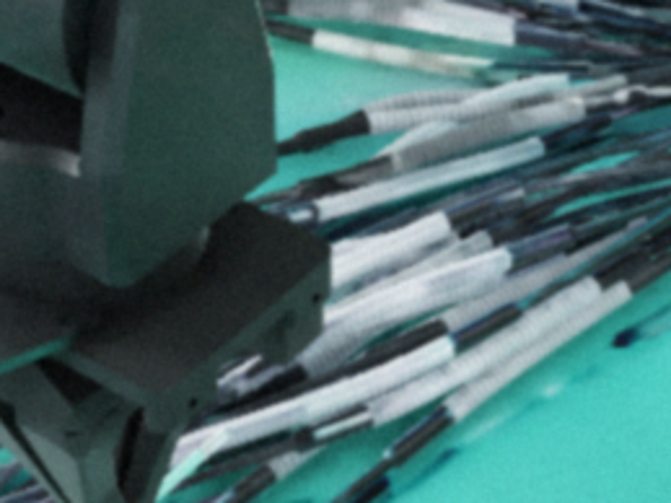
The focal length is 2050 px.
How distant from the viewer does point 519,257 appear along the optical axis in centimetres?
67.9

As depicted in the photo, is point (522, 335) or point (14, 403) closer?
point (14, 403)

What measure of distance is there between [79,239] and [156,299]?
36mm

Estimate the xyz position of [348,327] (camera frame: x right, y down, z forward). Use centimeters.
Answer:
(0.4, 2.4, 65.5)

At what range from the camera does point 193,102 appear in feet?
1.424

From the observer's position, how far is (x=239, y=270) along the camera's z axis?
47.7 centimetres

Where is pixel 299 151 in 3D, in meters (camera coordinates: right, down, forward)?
(-0.014, -0.038, 0.777)

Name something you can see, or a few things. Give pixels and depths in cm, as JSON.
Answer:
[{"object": "cables", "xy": [488, 107], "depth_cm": 76.6}]

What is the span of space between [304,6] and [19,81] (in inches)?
14.80

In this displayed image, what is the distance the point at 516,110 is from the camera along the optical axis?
767 millimetres

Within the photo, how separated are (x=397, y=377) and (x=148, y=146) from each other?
241 millimetres

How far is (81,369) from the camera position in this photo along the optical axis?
1.501 feet

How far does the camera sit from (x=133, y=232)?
0.435 m

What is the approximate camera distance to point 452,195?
2.434ft

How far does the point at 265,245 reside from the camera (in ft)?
1.589

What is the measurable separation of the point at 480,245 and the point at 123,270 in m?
0.276
